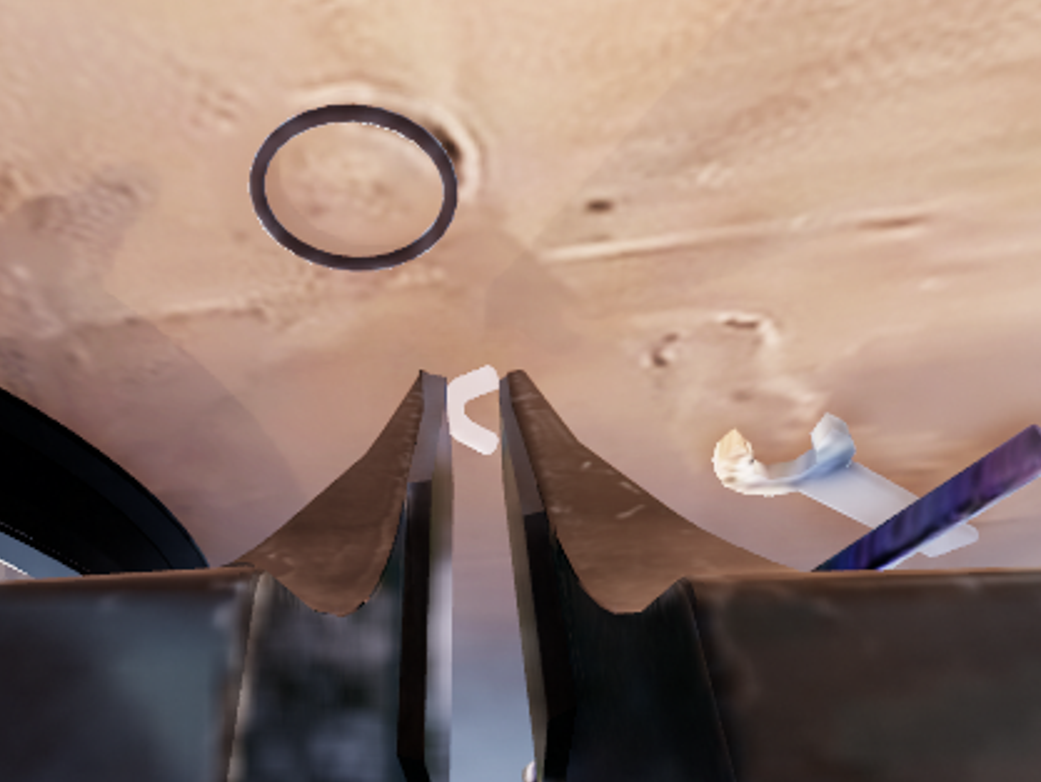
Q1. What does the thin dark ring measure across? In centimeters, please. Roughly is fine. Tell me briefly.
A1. About 3 cm, judging by the image.

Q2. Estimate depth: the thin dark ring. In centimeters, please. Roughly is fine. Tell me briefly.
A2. About 11 cm.

